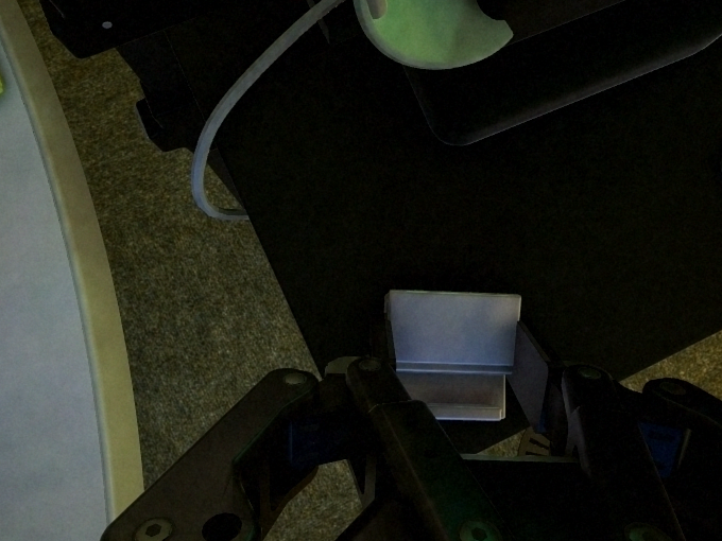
the spot at pixel (46, 7)-the spot at pixel (181, 186) closer to camera ... the spot at pixel (46, 7)
camera range gap the spot at pixel (706, 203) over the spot at pixel (454, 77) ... 3 cm
more remote of the cord @ (248, 79) and the spot at pixel (224, 228) ... the spot at pixel (224, 228)
